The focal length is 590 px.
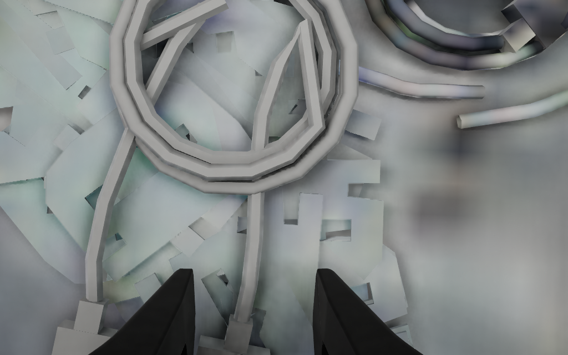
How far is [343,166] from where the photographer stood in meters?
0.128

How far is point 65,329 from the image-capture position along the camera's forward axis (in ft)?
0.384

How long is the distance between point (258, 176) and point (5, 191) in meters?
0.058

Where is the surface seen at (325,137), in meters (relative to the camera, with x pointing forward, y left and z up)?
(0.118, -0.008, 0.008)

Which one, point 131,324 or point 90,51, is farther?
point 90,51

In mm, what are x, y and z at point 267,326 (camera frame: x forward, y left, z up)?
(128, 4, -32)

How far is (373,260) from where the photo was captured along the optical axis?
5.14 inches

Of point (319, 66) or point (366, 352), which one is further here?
point (319, 66)

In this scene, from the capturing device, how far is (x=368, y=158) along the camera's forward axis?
0.435ft

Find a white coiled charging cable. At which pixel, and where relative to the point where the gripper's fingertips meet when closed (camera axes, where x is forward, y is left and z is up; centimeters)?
(302, 142), offset (-0.2, -0.9, 3.0)

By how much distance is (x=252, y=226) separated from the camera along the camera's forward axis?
0.120 m

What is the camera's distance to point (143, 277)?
5.05 inches

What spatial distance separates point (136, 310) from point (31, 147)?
42 millimetres

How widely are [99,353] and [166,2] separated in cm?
7.6

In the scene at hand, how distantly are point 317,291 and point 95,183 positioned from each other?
2.04 inches

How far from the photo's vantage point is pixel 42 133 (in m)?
0.127

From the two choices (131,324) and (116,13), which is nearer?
(131,324)

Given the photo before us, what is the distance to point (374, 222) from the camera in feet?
0.424
